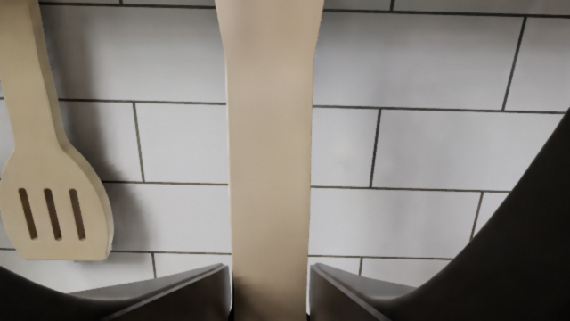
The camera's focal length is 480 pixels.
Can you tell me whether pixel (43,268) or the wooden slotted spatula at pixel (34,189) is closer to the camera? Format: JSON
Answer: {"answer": "wooden slotted spatula at pixel (34,189)"}
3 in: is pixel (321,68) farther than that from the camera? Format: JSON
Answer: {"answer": true}
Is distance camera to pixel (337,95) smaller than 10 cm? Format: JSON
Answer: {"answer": false}
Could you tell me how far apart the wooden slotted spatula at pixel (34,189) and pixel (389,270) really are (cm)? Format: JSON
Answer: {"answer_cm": 15.8}
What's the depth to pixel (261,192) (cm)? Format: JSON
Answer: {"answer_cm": 9.1}
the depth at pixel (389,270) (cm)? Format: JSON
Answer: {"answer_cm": 22.9}
